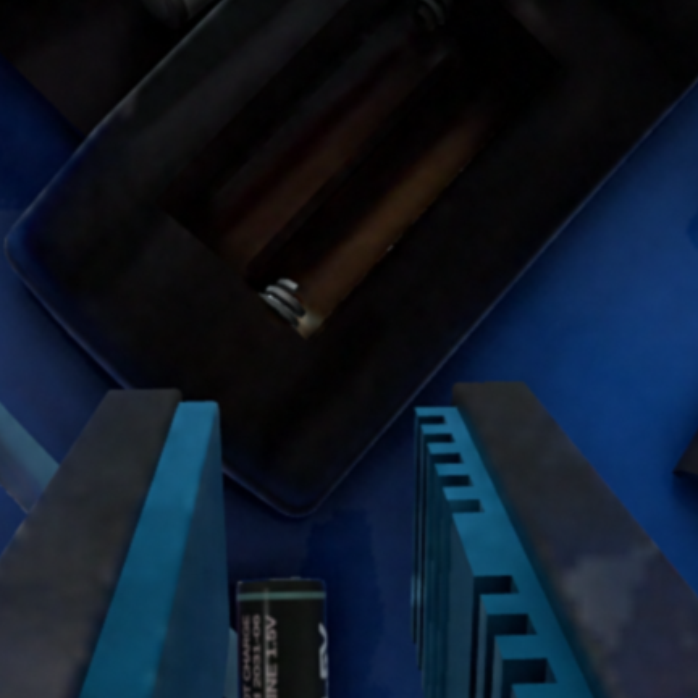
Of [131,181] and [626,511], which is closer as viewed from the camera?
[626,511]

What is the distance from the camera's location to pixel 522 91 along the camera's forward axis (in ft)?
0.445

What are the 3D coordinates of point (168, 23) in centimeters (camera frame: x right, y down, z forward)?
(-2.3, -4.1, 13.4)

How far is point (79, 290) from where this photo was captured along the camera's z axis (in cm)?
11.7

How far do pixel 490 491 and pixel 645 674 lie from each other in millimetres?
23

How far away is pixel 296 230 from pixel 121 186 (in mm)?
21

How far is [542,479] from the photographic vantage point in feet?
0.205

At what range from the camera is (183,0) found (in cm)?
13.0

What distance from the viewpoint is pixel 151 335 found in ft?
0.377

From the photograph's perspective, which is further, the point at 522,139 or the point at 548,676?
the point at 522,139

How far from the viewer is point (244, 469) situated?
0.116 meters

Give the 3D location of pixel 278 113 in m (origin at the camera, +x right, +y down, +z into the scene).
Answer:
(-0.009, -0.030, 0.133)

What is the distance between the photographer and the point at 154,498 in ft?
0.201

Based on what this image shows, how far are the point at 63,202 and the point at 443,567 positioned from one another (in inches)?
2.95

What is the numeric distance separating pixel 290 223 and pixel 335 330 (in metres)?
0.018

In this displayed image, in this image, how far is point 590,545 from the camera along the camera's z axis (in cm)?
5.4

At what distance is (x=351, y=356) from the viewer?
117 millimetres

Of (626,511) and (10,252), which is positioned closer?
(626,511)

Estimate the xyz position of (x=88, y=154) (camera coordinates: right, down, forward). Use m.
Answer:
(-0.031, -0.023, 0.122)

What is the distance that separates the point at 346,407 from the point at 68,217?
39 millimetres
